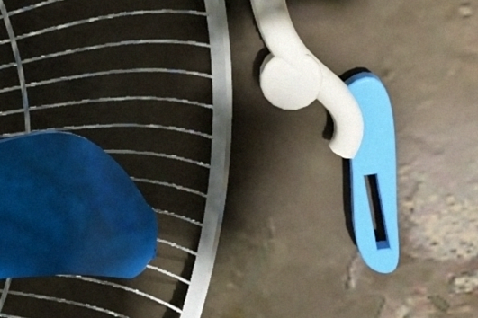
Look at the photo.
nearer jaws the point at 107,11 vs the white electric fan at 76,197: the white electric fan
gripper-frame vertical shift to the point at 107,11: down by 4.7 cm
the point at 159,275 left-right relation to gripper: left
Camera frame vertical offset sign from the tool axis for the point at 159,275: down
